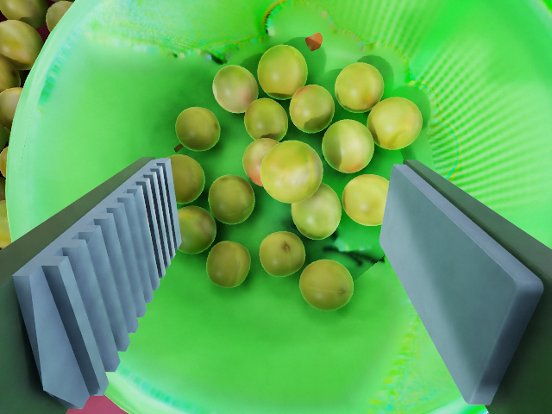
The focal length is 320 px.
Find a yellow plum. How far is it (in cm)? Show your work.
Location: (387, 122)
Opposite edges: (384, 99), (406, 146)
Span in pixels = √((406 - 384)² + (146 - 99)²) = 52 px
Actual span ≈ 3.5 cm
Depth = focal length · actual span / span in pixels = 320 · 3.5 / 52 = 21.5 cm
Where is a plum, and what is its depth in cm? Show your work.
Location: (335, 283)
Opposite edges: (299, 285), (353, 285)
Span in pixels = 353 - 299 = 54 px
Actual span ≈ 3.2 cm
Depth = focal length · actual span / span in pixels = 320 · 3.2 / 54 = 19.0 cm
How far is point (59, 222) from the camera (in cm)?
4.7
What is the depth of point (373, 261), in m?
0.219
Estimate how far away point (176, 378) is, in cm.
13.8
